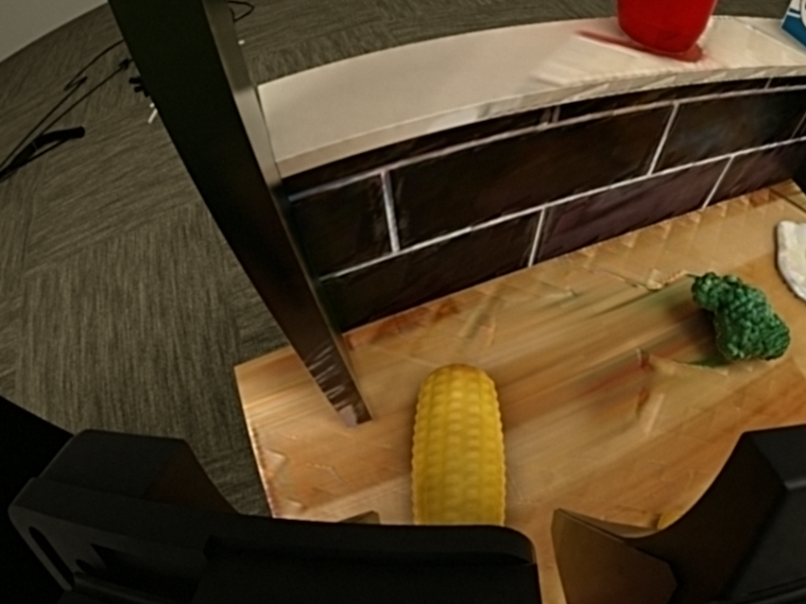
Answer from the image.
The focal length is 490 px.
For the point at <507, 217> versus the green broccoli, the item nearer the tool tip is the point at <507, 217>.
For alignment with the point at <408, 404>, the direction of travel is left.
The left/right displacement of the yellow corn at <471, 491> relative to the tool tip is 0.2 centimeters right.
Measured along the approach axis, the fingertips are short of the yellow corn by 1.4 centimeters.
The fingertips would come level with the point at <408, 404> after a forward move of 6.7 centimeters.
